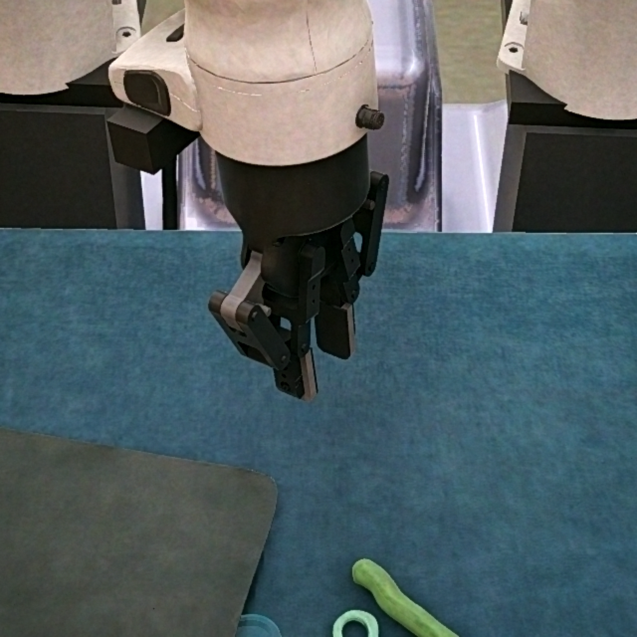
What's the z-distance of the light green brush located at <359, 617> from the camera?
94.2 centimetres.
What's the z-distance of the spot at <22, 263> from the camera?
116.0 centimetres.
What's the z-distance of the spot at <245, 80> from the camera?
66.8 centimetres.
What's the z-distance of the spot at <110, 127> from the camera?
74.1 centimetres.
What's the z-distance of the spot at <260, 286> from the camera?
75.2 centimetres.
